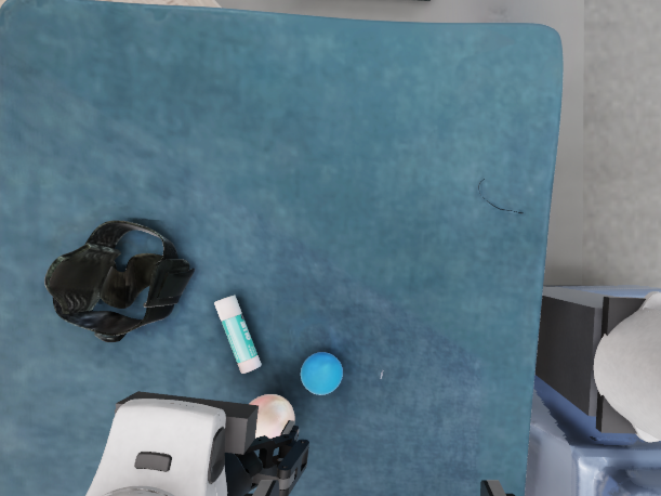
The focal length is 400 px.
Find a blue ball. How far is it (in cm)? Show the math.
Position in the image: (322, 370)
Edge pixels: (306, 388), (336, 358)
Size in pixels = sqrt((336 - 306)^2 + (388 - 358)^2) = 42 px
Real size: about 4.9 cm
Distance = focal length * real size / size in pixels = 400 * 4.9 / 42 = 46.7 cm
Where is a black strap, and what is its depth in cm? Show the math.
Position in the image: (70, 286)
Edge pixels: (67, 322), (170, 242)
Size in pixels = sqrt((170 - 67)^2 + (322 - 242)^2) = 130 px
Real size: about 15.2 cm
Distance = focal length * real size / size in pixels = 400 * 15.2 / 130 = 46.8 cm
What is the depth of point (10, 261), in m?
0.509
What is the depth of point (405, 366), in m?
0.514
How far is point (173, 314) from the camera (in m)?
0.512
